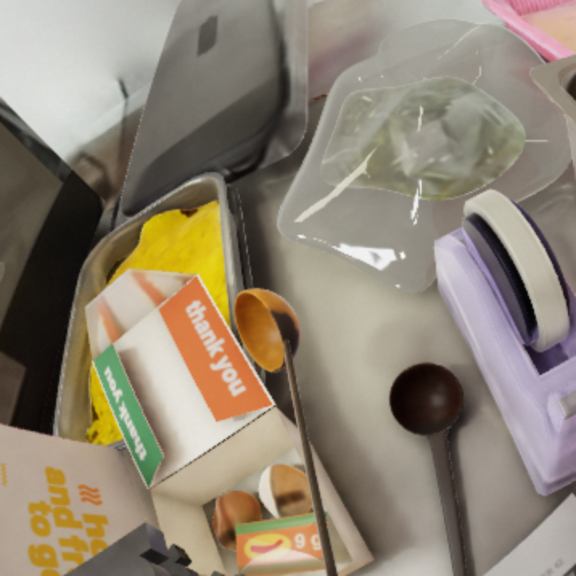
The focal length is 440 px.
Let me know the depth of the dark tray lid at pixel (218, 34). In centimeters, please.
56.9
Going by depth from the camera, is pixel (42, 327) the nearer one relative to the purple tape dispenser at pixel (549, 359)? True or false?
false
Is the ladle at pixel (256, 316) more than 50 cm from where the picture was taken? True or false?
false
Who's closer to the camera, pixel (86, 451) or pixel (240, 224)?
pixel (86, 451)
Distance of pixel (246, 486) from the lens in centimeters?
29.8
